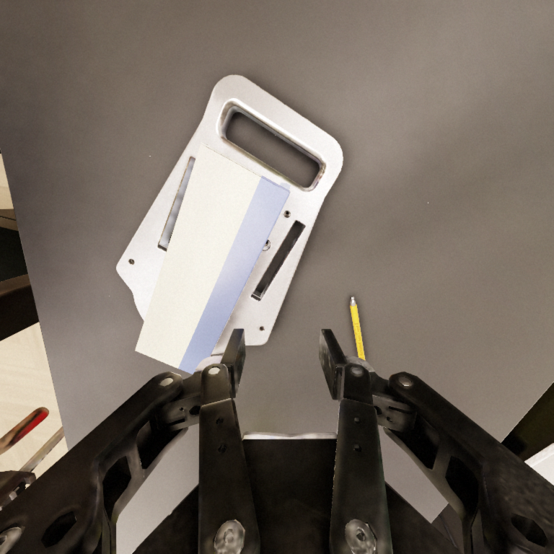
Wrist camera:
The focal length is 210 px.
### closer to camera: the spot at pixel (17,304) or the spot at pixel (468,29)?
spot at pixel (468,29)

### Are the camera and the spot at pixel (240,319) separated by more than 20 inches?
No.

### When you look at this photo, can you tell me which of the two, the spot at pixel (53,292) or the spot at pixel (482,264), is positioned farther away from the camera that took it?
spot at pixel (53,292)

